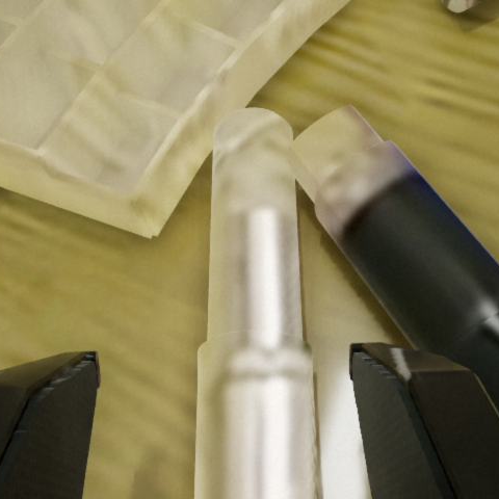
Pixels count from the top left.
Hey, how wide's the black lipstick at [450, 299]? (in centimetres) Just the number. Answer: 2.0
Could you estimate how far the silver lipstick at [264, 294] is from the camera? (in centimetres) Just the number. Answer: 12.6
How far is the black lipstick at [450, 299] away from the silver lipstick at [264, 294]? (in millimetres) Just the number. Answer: 32
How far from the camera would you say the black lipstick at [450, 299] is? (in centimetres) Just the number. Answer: 11.8
